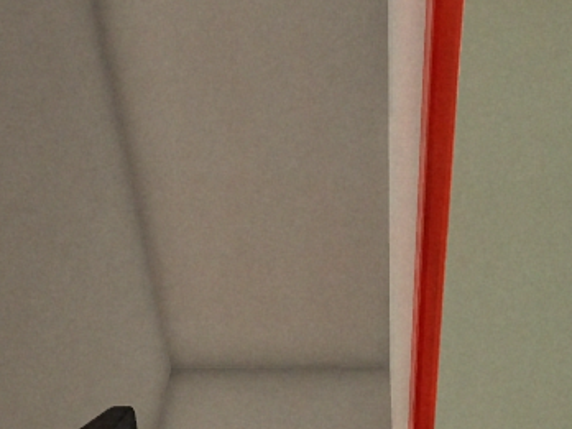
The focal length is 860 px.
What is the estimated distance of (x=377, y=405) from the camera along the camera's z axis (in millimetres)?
409

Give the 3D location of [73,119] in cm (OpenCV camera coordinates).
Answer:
(-7.2, -3.3, 30.0)

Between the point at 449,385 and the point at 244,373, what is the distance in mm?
774

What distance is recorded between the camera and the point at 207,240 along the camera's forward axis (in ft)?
1.271

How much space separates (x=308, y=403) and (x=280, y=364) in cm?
2.8

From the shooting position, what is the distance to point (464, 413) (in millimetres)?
1146

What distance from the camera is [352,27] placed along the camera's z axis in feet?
1.049

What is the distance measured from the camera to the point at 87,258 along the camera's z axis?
12.37 inches

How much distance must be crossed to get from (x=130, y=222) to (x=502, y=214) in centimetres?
87.6

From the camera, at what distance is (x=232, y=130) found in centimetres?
35.2

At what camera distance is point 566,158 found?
1165mm

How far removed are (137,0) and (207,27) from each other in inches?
1.07

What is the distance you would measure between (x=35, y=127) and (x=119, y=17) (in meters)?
0.077

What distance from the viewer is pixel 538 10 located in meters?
1.185

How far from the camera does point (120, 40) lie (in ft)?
1.089

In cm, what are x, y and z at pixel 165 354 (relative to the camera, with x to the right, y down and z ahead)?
(-5.8, 6.8, 42.7)

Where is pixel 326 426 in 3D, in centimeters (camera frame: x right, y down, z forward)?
(1.9, 9.9, 40.1)
